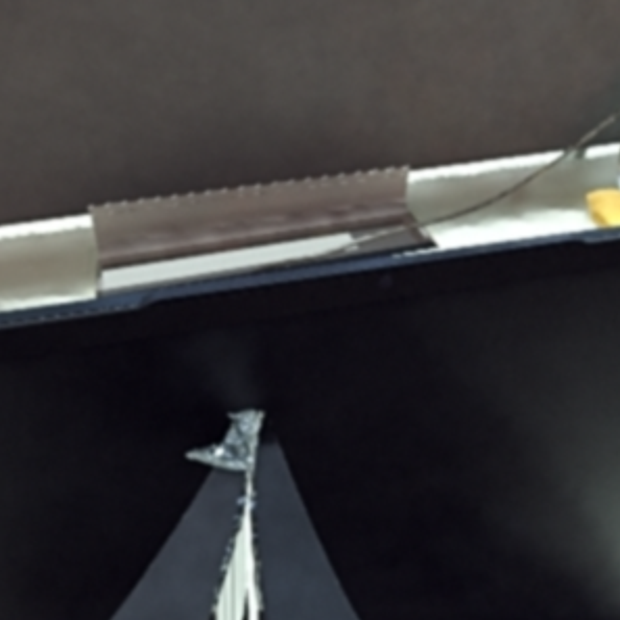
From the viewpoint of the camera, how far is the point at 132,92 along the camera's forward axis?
0.429 meters

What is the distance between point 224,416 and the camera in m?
0.106

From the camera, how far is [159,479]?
11.2 cm

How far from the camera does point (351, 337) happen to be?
4.06 inches

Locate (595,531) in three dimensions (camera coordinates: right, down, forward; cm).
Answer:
(9.7, 7.2, 18.7)

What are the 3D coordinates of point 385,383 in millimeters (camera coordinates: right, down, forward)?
(16, 14, 114)

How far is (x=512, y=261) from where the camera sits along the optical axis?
10.4 centimetres

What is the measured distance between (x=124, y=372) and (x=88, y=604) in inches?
2.92

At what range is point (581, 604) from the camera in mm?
221

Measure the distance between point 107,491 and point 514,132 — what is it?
0.670 metres

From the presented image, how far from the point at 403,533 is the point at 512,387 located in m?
0.056

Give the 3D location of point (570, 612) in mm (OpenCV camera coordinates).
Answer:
(103, 116, 222)

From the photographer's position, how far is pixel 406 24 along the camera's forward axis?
46.9 centimetres

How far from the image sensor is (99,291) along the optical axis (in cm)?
45.9

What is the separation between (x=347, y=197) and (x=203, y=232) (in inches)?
6.86

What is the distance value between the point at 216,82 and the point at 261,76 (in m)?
0.049

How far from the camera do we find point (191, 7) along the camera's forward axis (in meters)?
0.391
